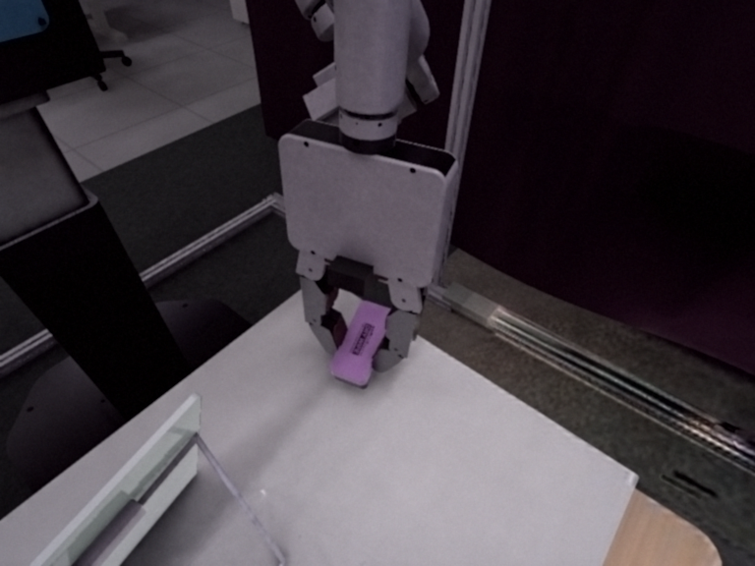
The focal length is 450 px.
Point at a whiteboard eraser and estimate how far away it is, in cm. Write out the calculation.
Position in the image: (358, 344)
Edge pixels: (346, 383), (377, 304)
Size in the image = √((377 − 346)² + (383 − 304)²) = 85 px
Actual size ≈ 11.0 cm
Depth = focal length × actual size / size in the image = 450 × 11.0 / 85 = 58.2 cm
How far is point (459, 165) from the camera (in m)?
1.190
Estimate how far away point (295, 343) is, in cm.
62.6
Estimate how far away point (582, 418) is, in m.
1.232
